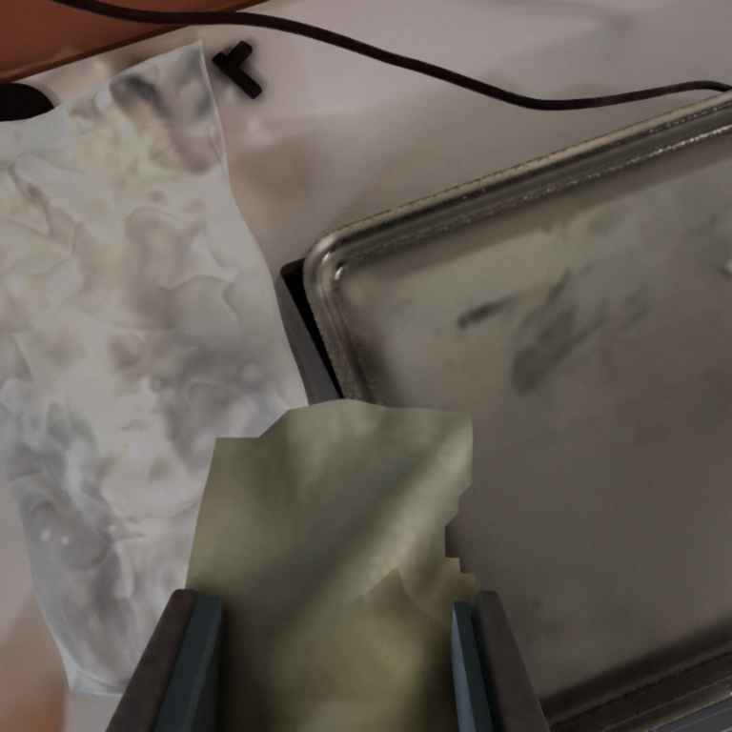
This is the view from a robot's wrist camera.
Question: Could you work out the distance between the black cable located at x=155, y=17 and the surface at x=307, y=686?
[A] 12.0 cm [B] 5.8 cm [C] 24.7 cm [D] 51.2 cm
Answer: C

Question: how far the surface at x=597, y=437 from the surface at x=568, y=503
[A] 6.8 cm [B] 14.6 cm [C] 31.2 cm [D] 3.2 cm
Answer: D

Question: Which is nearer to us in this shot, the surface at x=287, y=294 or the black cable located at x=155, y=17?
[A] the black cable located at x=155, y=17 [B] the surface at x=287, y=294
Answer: A

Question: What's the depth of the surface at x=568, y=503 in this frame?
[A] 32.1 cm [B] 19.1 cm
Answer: A

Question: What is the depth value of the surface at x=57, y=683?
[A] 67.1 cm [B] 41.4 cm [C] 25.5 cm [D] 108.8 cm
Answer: B

